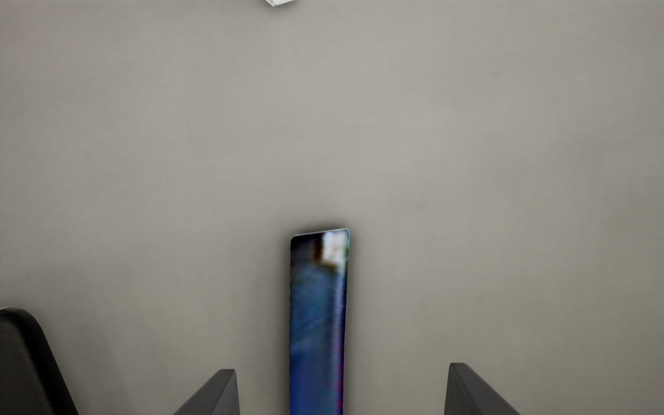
Give me the depth of the point at (200, 394). Around 9.4 cm.
depth from camera for the point at (301, 282) Estimated at 20.1 cm.
What distance is there between the point at (46, 355) and the point at (8, 393)? ~1.6 cm
What is the distance between the camera and the point at (46, 355)? 18.2 cm.
What's the z-distance of the point at (326, 336) from the camera? Estimated at 20.0 cm.
From where this photo was taken, how far away is the point at (8, 393)? Looks like 17.9 cm.
Estimate how far from the lens the point at (7, 382) is. Close to 17.9 cm.
